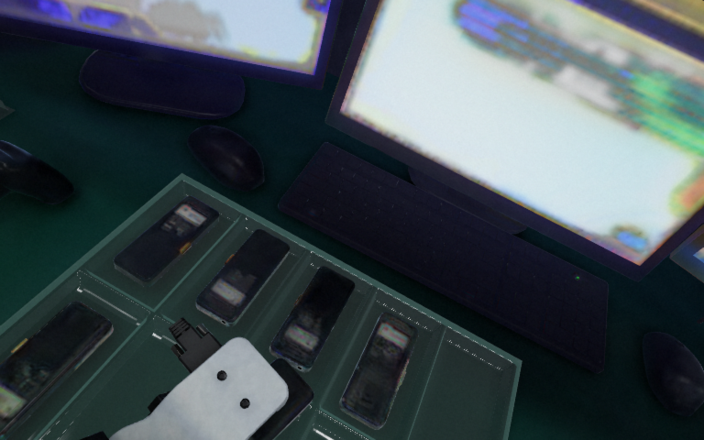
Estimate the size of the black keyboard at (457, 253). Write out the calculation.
True size ≈ 43.1 cm
Endpoints: (300, 172), (605, 330)
Size in pixels = √((605 - 300)² + (330 - 172)²) = 343 px
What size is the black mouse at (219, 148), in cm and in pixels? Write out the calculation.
True size ≈ 11.1 cm
Endpoints: (199, 128), (257, 186)
Size in pixels = √((257 - 199)² + (186 - 128)²) = 82 px
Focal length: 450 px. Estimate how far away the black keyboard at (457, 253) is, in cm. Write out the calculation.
Distance from the camera = focal length × true size / size in pixels = 450 × 43.1 / 343 = 56.5 cm
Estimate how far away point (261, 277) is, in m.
0.47
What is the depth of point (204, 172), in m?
0.57
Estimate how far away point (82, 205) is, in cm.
49.1
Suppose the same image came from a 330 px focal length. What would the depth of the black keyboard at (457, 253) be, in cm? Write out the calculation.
Distance from the camera = focal length × true size / size in pixels = 330 × 43.1 / 343 = 41.5 cm
